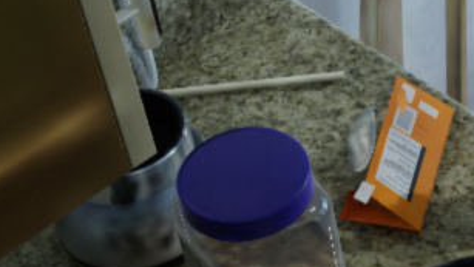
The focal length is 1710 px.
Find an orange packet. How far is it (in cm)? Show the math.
Location: (392, 189)
Endpoints: (347, 141), (438, 166)
Size in pixels = √((438 − 347)² + (166 − 141)²) = 94 px
True size ≈ 9.2 cm
Distance = focal length × true size / size in pixels = 1710 × 9.2 / 94 = 167.4 cm
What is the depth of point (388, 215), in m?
1.599
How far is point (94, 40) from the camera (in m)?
0.963
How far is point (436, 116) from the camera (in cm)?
168.1
